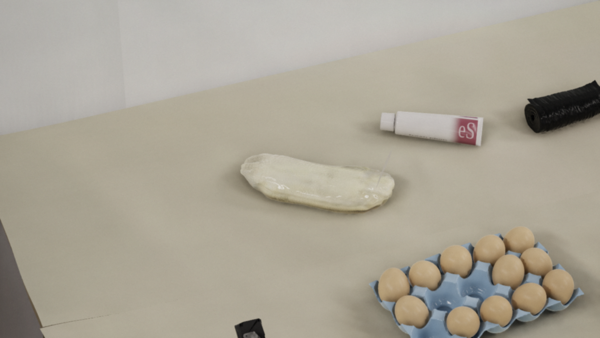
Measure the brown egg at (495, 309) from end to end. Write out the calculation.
Physical size: about 4.1 cm
Endpoints: (480, 305), (512, 314)
Size in pixels = sqrt((512 - 480)^2 + (314 - 305)^2) = 33 px
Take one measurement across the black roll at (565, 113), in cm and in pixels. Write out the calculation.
Physical size: about 5.0 cm
Endpoints: (559, 92), (569, 125)
Size in pixels = sqrt((569 - 559)^2 + (125 - 92)^2) = 34 px
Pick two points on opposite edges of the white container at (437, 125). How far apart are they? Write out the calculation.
Physical size: about 3.7 cm
Endpoints: (436, 139), (439, 114)
Size in pixels = sqrt((439 - 436)^2 + (139 - 114)^2) = 25 px
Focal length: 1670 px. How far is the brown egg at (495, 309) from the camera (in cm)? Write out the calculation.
Depth = focal length * physical size / size in pixels = 1670 * 4.1 / 33 = 207.5 cm
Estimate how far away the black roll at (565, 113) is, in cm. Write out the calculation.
Depth = focal length * physical size / size in pixels = 1670 * 5.0 / 34 = 245.6 cm
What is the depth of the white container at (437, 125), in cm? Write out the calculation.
Depth = focal length * physical size / size in pixels = 1670 * 3.7 / 25 = 247.2 cm
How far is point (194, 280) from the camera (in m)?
2.192
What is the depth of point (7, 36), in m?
2.314
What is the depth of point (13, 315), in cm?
264.2
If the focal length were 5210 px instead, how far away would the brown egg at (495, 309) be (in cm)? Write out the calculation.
Depth = focal length * physical size / size in pixels = 5210 * 4.1 / 33 = 647.3 cm
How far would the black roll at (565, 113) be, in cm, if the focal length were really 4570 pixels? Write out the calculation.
Depth = focal length * physical size / size in pixels = 4570 * 5.0 / 34 = 672.1 cm
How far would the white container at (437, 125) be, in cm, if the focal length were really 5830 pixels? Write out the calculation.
Depth = focal length * physical size / size in pixels = 5830 * 3.7 / 25 = 862.8 cm
